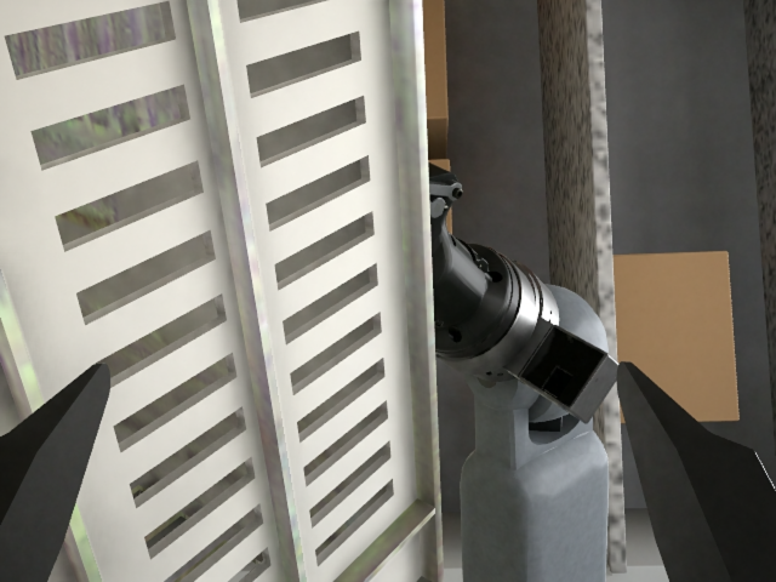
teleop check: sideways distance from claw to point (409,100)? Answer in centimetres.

Right 1.2cm

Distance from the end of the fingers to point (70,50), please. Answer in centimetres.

Around 27.9cm

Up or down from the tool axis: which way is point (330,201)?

Down

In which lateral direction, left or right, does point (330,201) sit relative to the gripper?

Left

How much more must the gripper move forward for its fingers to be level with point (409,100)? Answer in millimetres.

Around 124mm

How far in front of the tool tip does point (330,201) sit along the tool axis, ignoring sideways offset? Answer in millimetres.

Around 98mm

